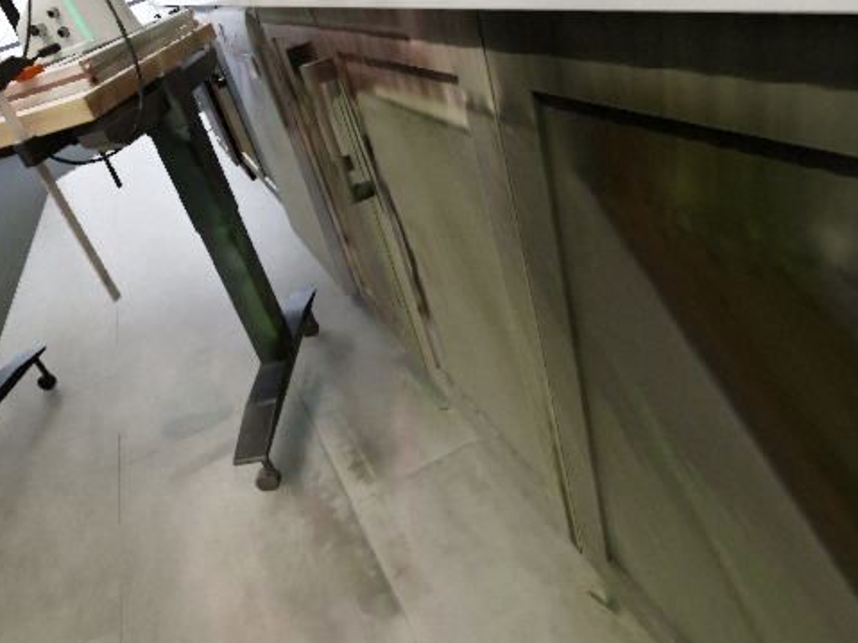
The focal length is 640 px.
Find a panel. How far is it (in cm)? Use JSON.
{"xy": [255, 65], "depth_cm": 143.3}
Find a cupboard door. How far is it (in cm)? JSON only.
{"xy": [477, 323], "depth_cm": 88.5}
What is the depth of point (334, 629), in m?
1.009
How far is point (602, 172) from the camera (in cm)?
46.1
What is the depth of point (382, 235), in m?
1.144
